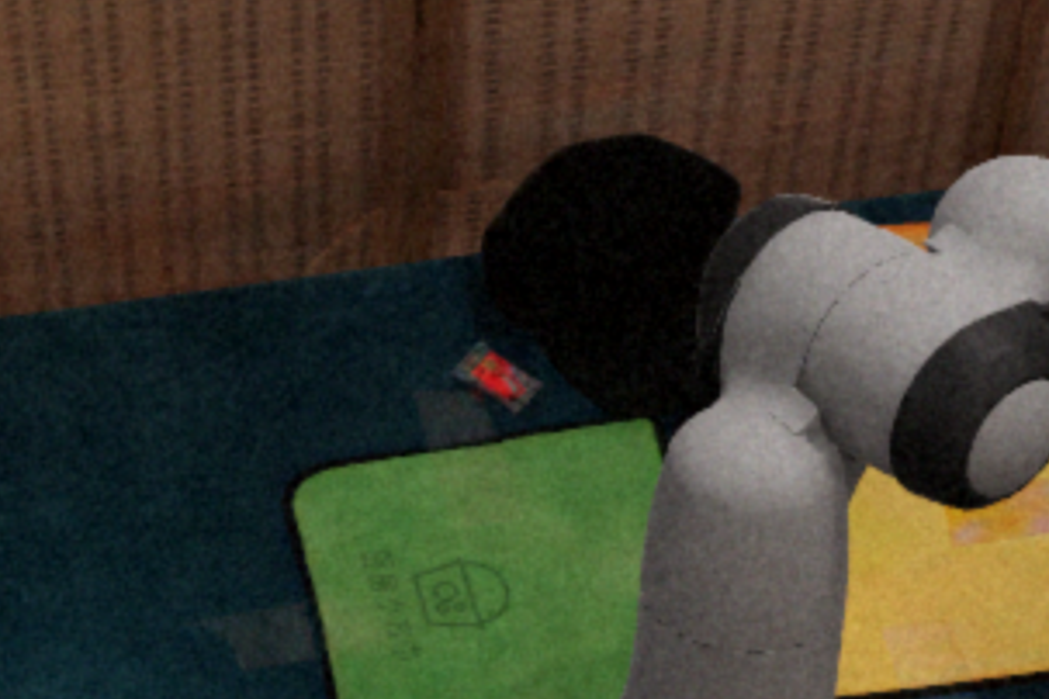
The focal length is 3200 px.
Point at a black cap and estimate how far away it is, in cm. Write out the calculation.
Pixel: (600, 268)
Opposite edges: (586, 397), (623, 135)
Size in the image = √((623 − 586)² + (397 − 135)²) = 265 px
Physical size ≈ 21.2 cm
Depth = focal length × physical size ÷ size in the image = 3200 × 21.2 ÷ 265 = 256.0 cm
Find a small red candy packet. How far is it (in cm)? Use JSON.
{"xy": [486, 365], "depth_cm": 251.3}
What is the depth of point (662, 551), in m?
1.667
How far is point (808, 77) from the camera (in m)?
2.800
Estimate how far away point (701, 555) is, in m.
1.645
